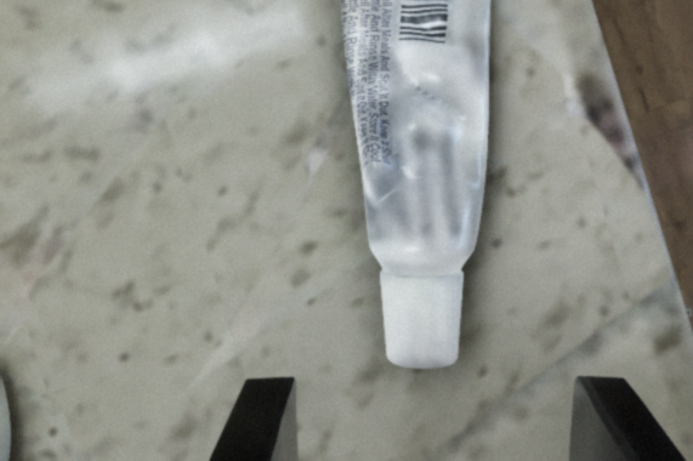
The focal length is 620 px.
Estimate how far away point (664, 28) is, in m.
0.999
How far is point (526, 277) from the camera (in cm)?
15.0
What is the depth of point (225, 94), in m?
0.150
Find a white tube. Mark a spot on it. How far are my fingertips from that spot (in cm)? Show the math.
Where the fingertips would meet: pixel (431, 430), depth ≈ 9.4 cm
White tube: pixel (390, 21), depth ≈ 14.1 cm
Forward = object depth - fingertip depth = 14.1 - 9.4 = 4.7 cm
Right of the fingertips ≈ -0.6 cm
Down from the fingertips ≈ -7.3 cm
Straight-line distance = √(forward² + right² + down²) = √(4.7² + (-0.6)² + (-7.3)²) = 8.7 cm
